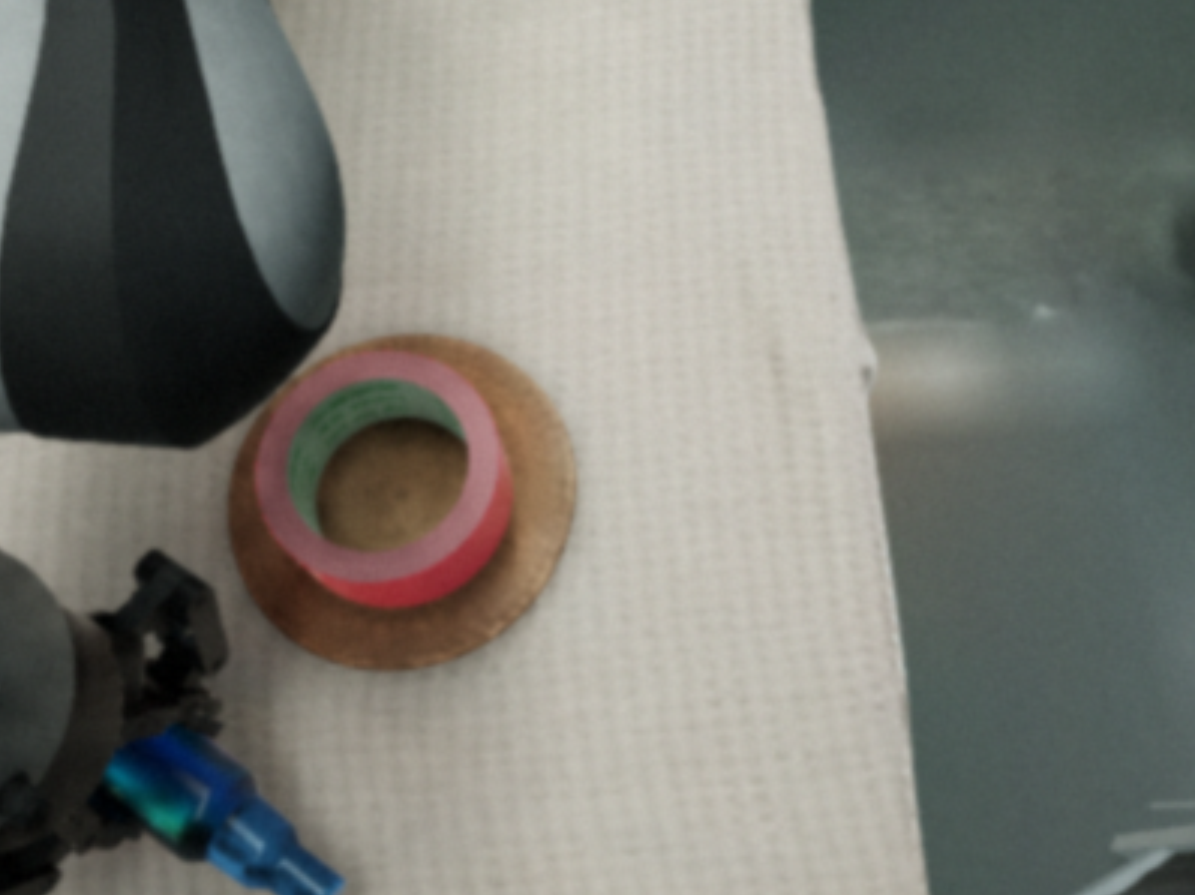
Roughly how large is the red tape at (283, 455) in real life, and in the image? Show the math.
True span ≈ 11.0 cm
Opposite edges: (297, 387), (480, 570)
Span in pixels = √((480 − 297)² + (570 − 387)²) = 259 px
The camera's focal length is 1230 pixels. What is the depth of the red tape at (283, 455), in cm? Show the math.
Distance from the camera = focal length × true span / span in pixels = 1230 × 11.0 / 259 = 52.2 cm
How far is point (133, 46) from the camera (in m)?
0.210
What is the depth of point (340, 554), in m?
0.493
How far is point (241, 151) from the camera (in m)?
0.227
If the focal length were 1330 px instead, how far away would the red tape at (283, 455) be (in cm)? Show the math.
Distance from the camera = focal length × true span / span in pixels = 1330 × 11.0 / 259 = 56.5 cm
